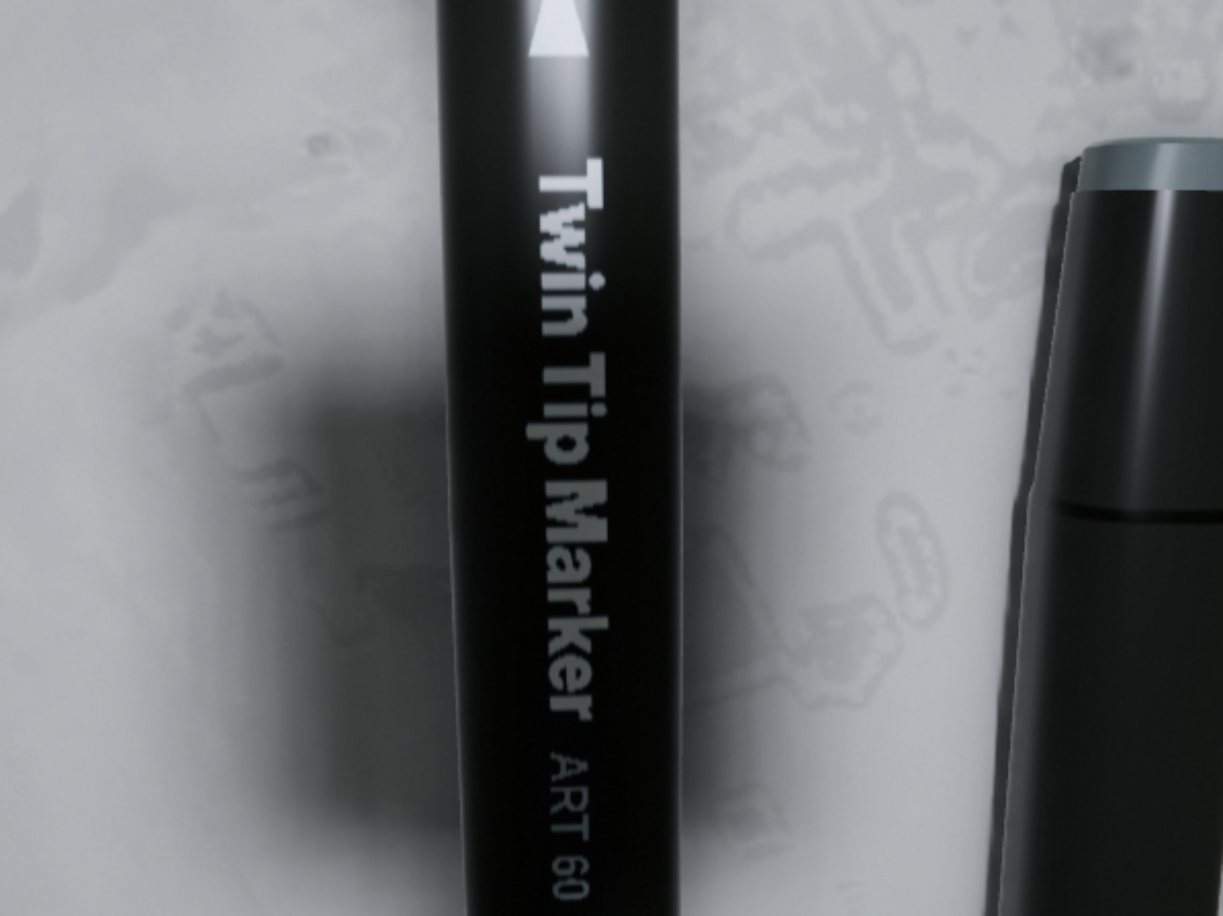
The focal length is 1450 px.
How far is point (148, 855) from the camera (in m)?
0.117
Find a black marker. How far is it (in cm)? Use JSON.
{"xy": [557, 123], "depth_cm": 8.4}
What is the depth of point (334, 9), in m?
0.104
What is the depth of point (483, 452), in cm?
8.8
